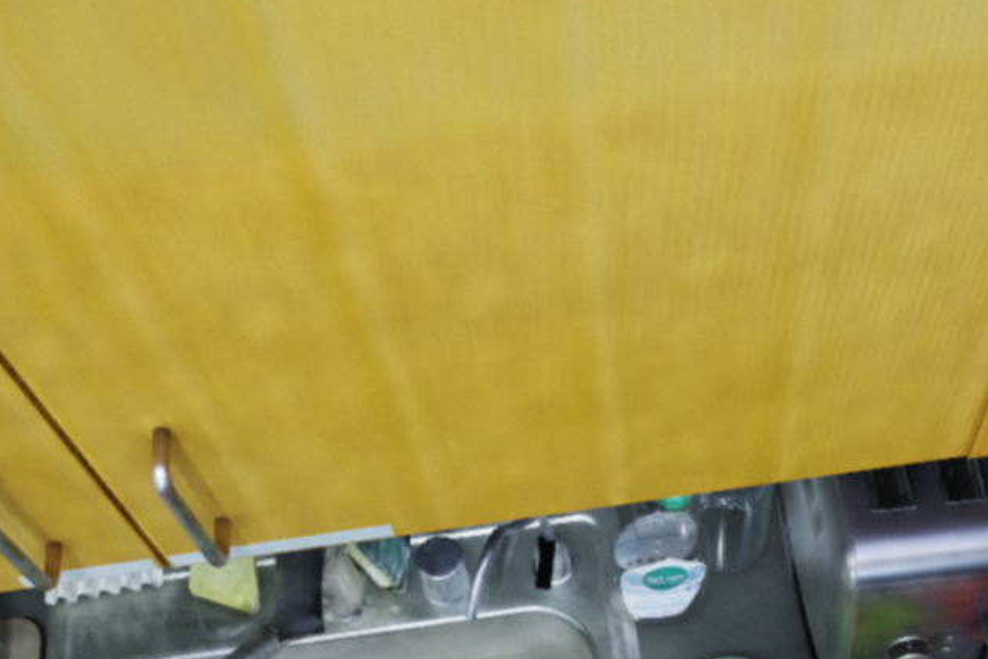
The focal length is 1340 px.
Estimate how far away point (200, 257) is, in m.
0.534
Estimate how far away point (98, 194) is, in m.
0.496
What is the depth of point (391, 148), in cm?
49.3
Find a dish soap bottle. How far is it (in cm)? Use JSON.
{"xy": [659, 540], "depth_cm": 106.5}
